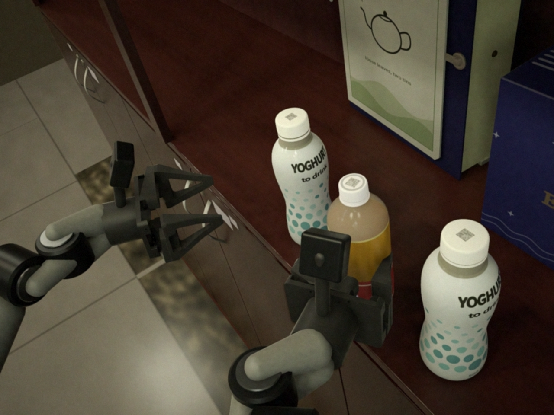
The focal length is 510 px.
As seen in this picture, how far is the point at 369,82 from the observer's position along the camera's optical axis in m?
0.838

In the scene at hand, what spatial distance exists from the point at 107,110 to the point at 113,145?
18.01 inches

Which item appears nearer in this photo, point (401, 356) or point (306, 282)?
point (306, 282)

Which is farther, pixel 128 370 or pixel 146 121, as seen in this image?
pixel 128 370

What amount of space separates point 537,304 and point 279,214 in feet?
1.204

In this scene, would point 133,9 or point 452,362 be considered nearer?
point 452,362

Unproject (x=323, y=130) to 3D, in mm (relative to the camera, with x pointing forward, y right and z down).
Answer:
(909, 84, -138)

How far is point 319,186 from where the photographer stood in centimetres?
64.3

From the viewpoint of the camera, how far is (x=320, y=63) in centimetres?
107.2

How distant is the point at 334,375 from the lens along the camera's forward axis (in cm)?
81.9

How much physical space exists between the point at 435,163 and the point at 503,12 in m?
0.246

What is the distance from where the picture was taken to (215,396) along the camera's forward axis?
5.270 feet

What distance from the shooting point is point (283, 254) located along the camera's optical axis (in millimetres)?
723

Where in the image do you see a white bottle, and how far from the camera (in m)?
(445, 338), 0.503 m

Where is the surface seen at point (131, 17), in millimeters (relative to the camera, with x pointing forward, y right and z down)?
(1438, -411, -536)

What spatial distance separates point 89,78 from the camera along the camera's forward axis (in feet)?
4.873

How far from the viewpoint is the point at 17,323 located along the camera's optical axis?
1.976 feet

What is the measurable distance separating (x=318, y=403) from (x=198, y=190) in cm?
60.5
